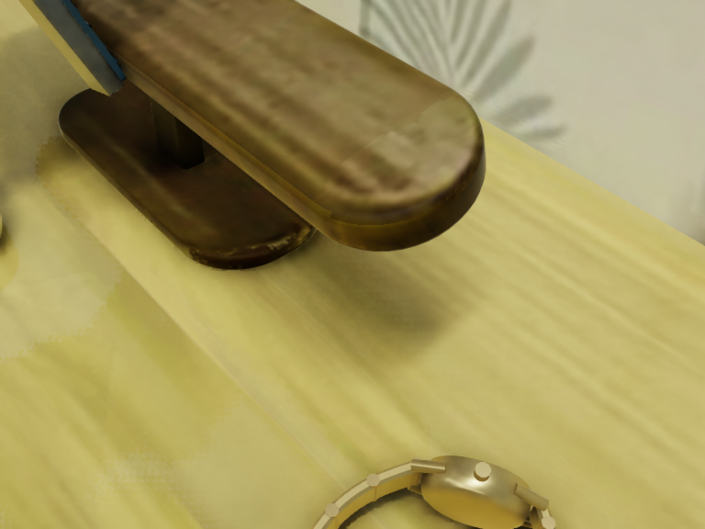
(1) Find the distance between the gold watch at pixel x=442, y=487 and the camera.
Solution: 175 mm
(2) Depth reading at point x=552, y=300?
Solution: 245 mm
(3) What depth does the camera see point x=190, y=8 at?
Solution: 233 mm
(4) In the actual world, the gold watch at pixel x=442, y=487 is how far from point x=370, y=436?
Solution: 34 mm
